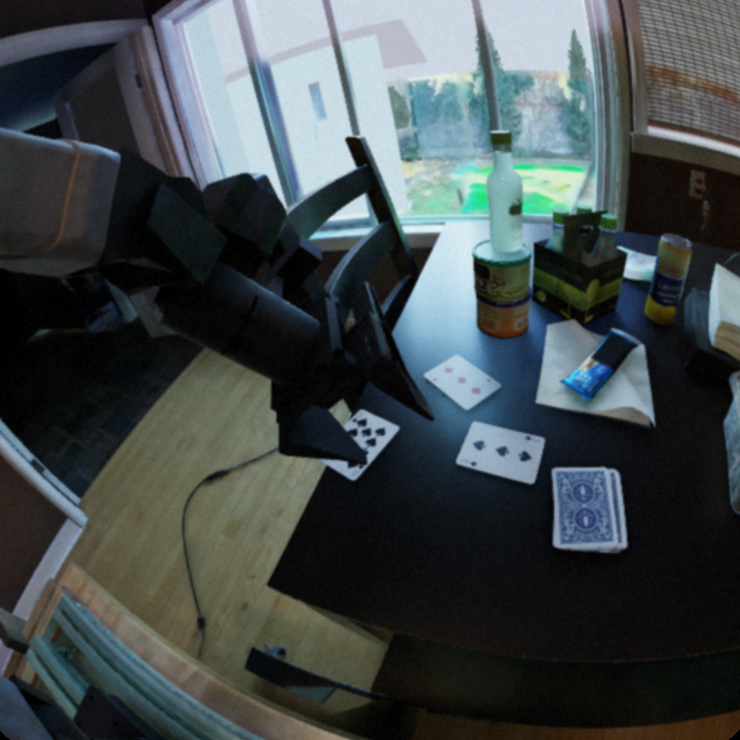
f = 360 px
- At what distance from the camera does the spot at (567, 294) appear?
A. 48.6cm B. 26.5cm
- A
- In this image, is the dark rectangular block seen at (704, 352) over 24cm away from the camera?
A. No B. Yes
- B
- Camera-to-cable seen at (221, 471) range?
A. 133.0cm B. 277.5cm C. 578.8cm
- A
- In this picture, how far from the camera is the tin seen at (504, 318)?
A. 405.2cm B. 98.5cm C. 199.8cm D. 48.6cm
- D
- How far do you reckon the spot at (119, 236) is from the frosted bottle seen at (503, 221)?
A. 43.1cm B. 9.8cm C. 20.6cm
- A
